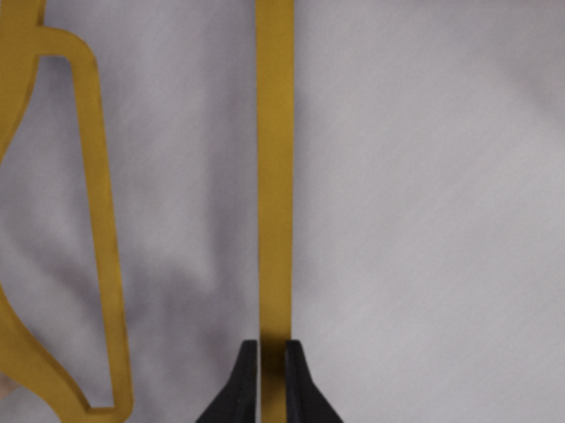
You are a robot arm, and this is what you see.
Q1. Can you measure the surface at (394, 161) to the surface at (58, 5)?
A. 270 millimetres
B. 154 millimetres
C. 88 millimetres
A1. B.

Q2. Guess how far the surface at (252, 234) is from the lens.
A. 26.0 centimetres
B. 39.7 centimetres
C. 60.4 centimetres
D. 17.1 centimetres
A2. D.

